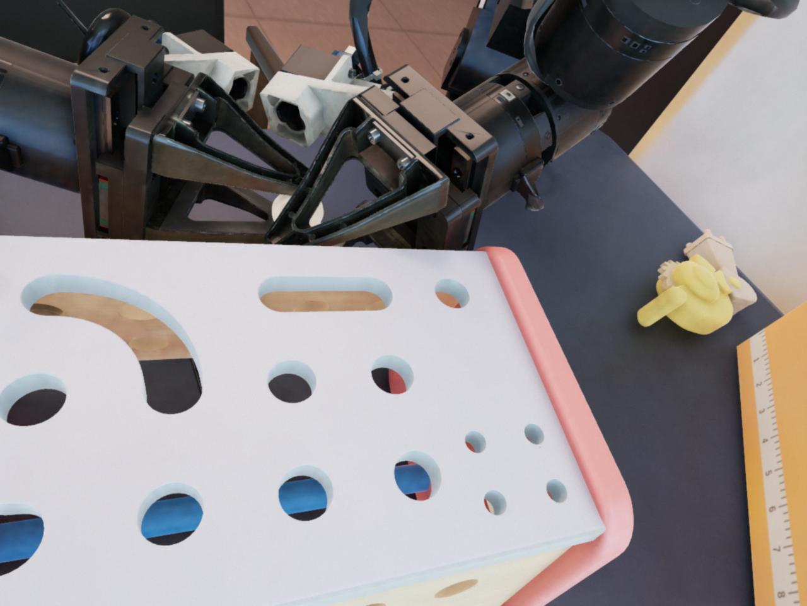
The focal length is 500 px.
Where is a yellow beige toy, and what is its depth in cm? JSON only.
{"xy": [696, 286], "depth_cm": 46.2}
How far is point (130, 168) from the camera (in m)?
0.212
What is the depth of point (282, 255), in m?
0.191
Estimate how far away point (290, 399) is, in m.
0.322
